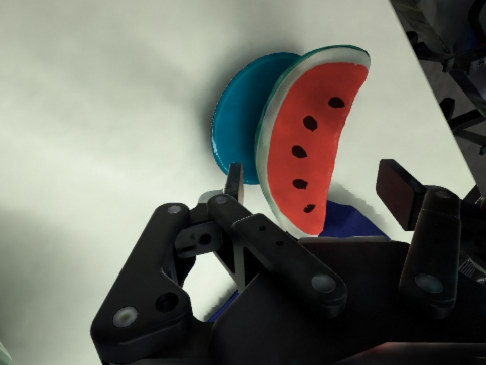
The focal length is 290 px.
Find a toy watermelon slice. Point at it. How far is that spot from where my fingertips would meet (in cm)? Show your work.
Where the fingertips would meet: pixel (307, 169), depth ~ 17.1 cm
Toy watermelon slice: pixel (302, 160), depth ~ 17.8 cm
Forward = object depth - fingertip depth = 17.8 - 17.1 = 0.7 cm
Right of the fingertips ~ -0.1 cm
Down from the fingertips ~ -0.5 cm
Straight-line distance = sqrt(forward**2 + right**2 + down**2) = sqrt(0.7**2 + (-0.1)**2 + (-0.5)**2) = 0.9 cm
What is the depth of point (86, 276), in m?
0.205
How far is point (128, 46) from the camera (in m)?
0.157
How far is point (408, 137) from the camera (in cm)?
31.0
